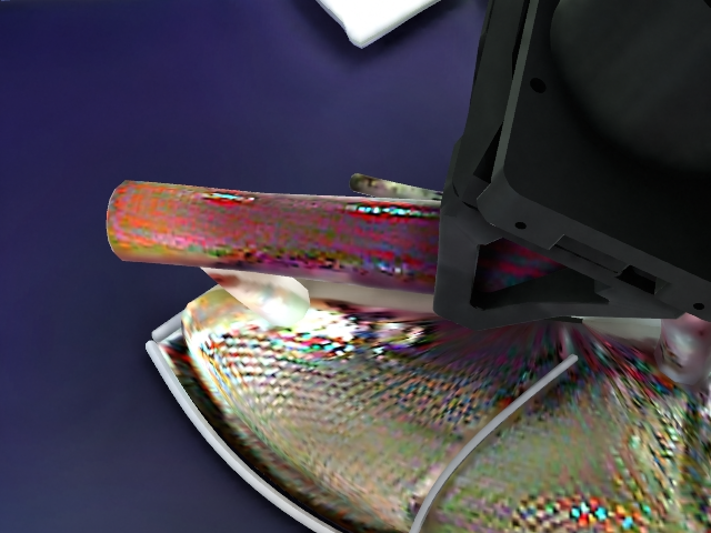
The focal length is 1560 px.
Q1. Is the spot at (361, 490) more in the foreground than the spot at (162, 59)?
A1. Yes.

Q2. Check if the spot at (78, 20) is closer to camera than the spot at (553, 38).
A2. No.

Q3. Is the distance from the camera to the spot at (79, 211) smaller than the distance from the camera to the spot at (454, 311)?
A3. No.

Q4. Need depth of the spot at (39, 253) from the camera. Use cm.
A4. About 56.4 cm.

